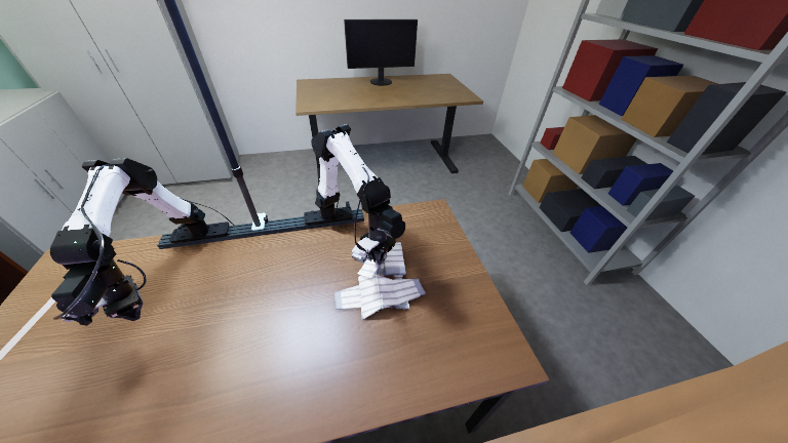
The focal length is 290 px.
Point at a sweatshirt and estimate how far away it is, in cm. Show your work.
Location: (381, 284)
Edge pixels: (336, 309), (403, 276)
Apparent size = sqrt((403 - 336)**2 + (309 - 276)**2) = 75 px
True size ~ 25.7 cm
Depth = focal length * true size / apparent size = 290 * 25.7 / 75 = 99.4 cm
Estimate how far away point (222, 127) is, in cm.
89.5
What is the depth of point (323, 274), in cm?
104.5
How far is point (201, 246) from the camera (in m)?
1.123
